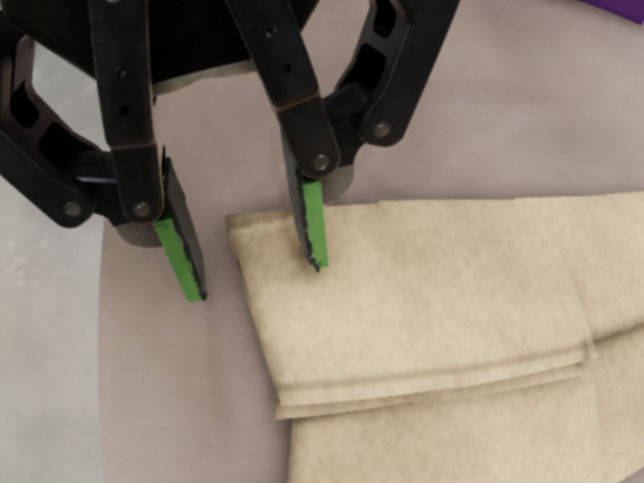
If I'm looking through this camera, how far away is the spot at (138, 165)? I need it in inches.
The depth is 3.6in.

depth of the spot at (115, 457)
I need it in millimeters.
The camera is 135mm from the spot at (115, 457).

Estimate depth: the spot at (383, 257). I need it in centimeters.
Estimated at 15.1cm.

